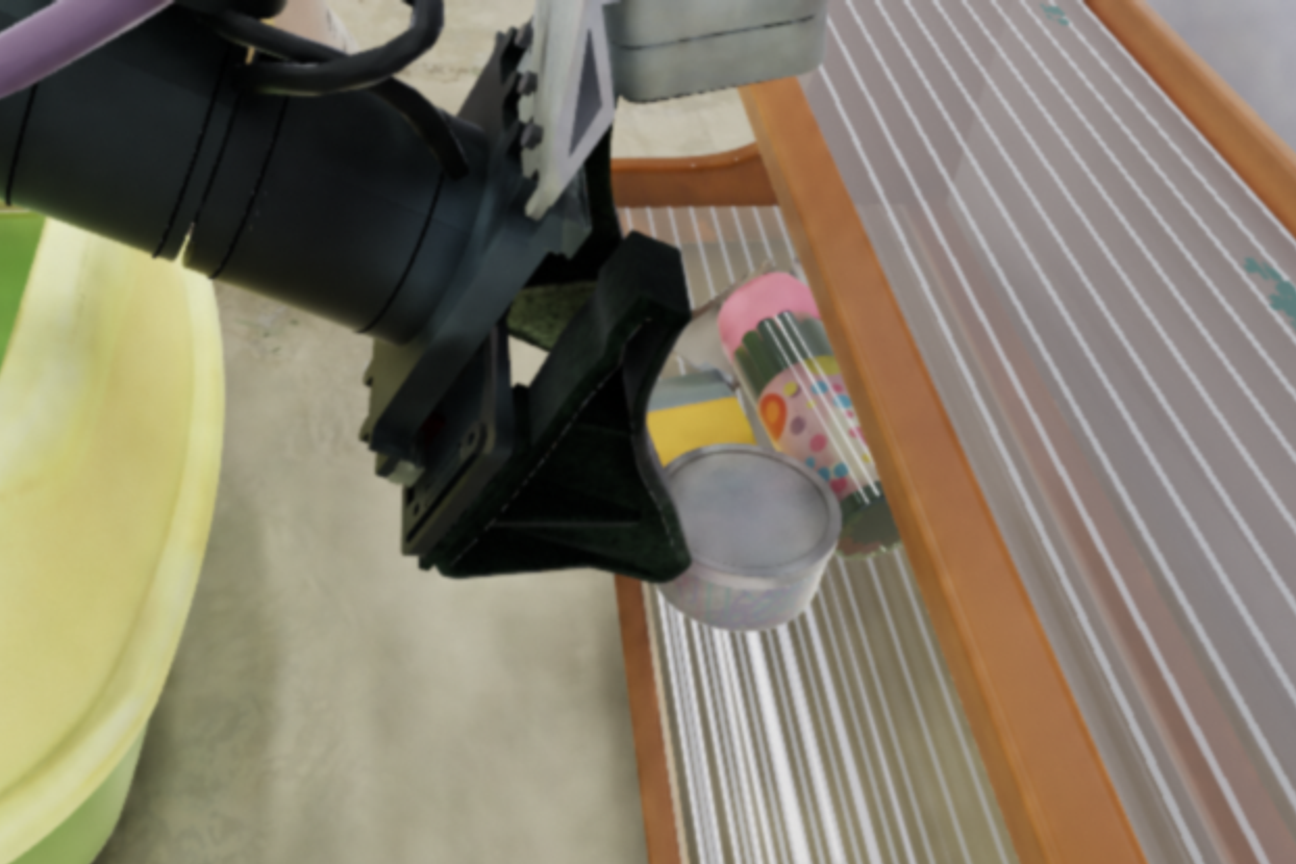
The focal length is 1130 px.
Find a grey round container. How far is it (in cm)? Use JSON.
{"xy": [738, 615], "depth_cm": 36.9}
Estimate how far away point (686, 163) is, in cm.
54.2
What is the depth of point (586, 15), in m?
0.20
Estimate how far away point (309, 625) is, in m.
0.41
